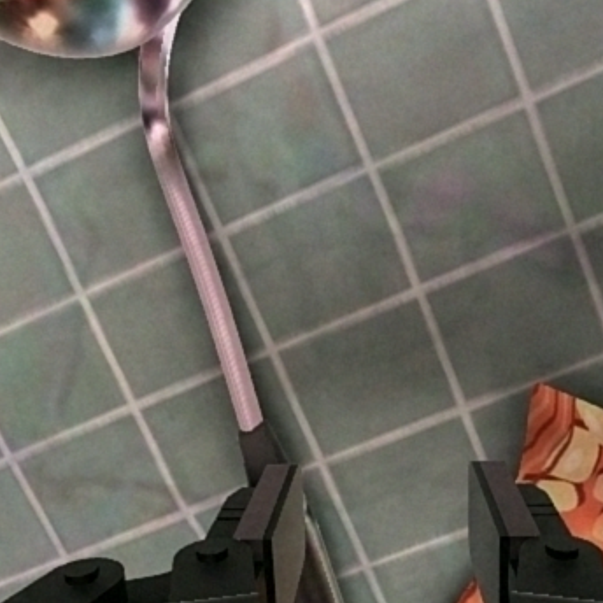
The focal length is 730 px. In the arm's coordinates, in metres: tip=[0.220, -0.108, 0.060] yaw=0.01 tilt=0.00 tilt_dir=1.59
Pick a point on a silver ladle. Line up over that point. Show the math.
Silver ladle: pixel (28, 0)
Spot straight below the gripper: (384, 406)
Offset right in the image ≈ -0.070 m
Offset up in the image ≈ 0.106 m
Image right, in the arm's axes = (cos(yaw), sin(yaw)) = (cos(0.01), sin(0.01)) = (1.000, 0.010)
Image up, in the arm's axes = (-sin(yaw), cos(yaw)) = (-0.010, 1.000)
Move = offset right · image right + offset up · image up = -0.070 · (1.000, 0.010) + 0.106 · (-0.010, 1.000) = (-0.071, 0.105) m
Goal = tip + move = (0.220, -0.108) + (-0.071, 0.105) = (0.149, -0.003) m
Length of the move = √((-0.071)² + 0.105²) = 0.127 m
Lined up already (within 0.02 m)? 0.127 ≥ 0.02, so no
